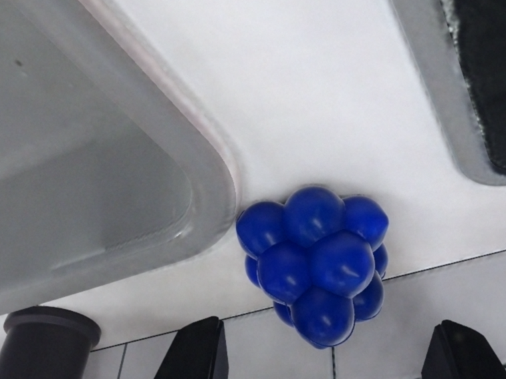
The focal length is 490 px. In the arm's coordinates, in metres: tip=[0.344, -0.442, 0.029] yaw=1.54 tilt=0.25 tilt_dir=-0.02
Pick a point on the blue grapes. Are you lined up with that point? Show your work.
Blue grapes: at (299, 239)
Where the gripper would land: (321, 289)
Error right in the picture ~ -0.005 m
Error up in the picture ~ 0.016 m
Picture right, in the arm's axes = (cos(yaw), sin(yaw)) = (cos(1.54), sin(1.54)) = (0.031, 1.000)
Picture up, in the arm's axes = (-sin(yaw), cos(yaw)) = (-1.000, 0.031)
Move = error right * picture right + error up * picture up = -0.005 * (0.031, 1.000) + 0.016 * (-1.000, 0.031) = (-0.016, -0.005) m
Target = tip + move = (0.344, -0.442) + (-0.016, -0.005) = (0.328, -0.447) m
Distance to move = sqrt((-0.016)**2 + (-0.005)**2) = 0.017 m
Lined up (within 0.02 m)? 0.017 < 0.02, so yes
